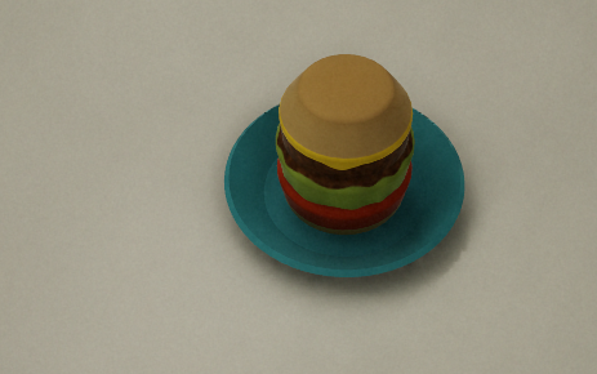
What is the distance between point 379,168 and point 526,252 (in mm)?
73

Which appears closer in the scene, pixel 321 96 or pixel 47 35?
pixel 321 96

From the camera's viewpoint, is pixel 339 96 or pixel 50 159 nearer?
pixel 339 96

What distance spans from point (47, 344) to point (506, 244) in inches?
7.05

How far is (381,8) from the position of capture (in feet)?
1.573

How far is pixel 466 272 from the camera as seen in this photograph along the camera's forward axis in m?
0.383

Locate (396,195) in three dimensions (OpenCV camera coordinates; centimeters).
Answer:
(3.8, 0.3, 38.2)

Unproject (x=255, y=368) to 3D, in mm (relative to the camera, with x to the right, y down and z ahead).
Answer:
(-15, 65, 360)

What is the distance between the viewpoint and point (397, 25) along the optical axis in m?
0.472

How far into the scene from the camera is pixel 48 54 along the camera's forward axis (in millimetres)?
463

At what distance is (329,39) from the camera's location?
0.467 meters

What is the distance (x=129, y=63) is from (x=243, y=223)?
0.384ft

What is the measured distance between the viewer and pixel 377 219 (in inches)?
15.14

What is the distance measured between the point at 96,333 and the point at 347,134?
0.389ft

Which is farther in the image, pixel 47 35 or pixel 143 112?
pixel 47 35

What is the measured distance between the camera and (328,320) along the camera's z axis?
37.2 centimetres

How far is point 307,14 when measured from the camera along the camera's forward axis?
47.8 centimetres

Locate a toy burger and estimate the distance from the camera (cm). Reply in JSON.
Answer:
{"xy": [352, 177], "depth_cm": 36.2}
